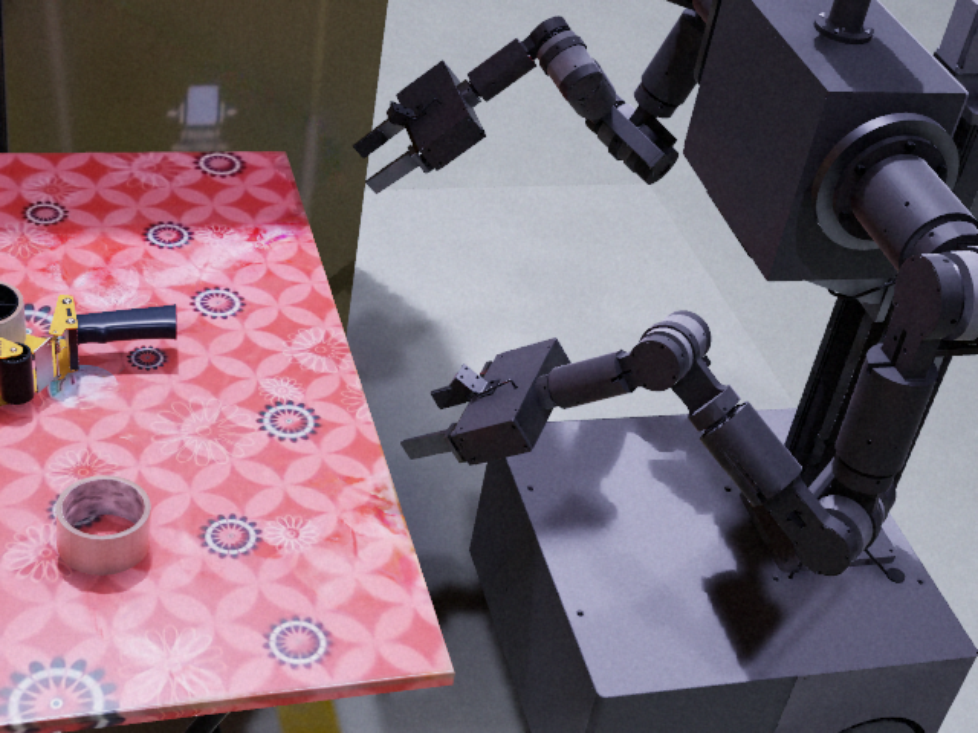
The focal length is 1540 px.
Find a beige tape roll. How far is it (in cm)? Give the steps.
Location: (93, 497)
Edges: (103, 475), (103, 575)
Apparent size = 575 - 475 = 100 px
Actual size ~ 9.9 cm
Distance = focal length * actual size / apparent size = 1540 * 9.9 / 100 = 152.5 cm
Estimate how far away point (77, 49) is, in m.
2.262
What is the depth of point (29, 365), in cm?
158.5
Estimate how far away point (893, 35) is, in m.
1.760
